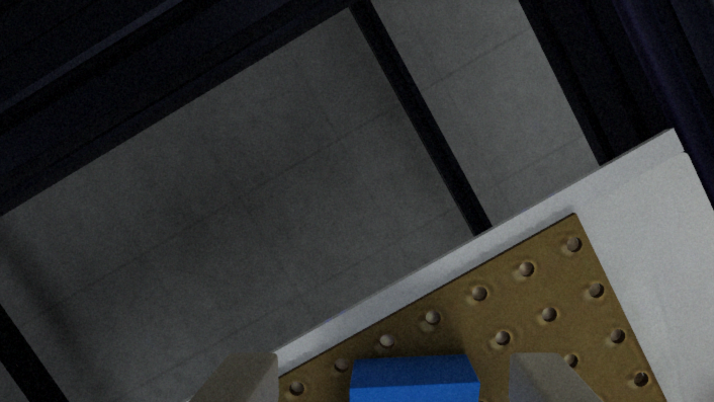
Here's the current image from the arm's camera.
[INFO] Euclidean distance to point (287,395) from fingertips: 3.7 inches.
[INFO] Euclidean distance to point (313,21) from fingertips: 7.7 inches.
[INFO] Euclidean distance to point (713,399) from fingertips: 7.3 inches.
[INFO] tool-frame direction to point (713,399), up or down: Down.
